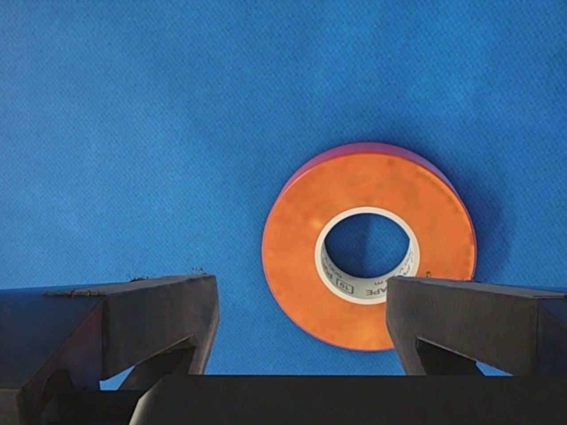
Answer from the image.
Range to the surface at (186,367)?
A) 6.9 inches B) 10.2 inches C) 4.6 inches
C

Check: the orange-red tape roll at (366,170) nearer than 4.3 inches to camera?
A) No B) Yes
A

i need the depth for the surface at (161,8)
A) 8.2 inches B) 4.2 inches
A

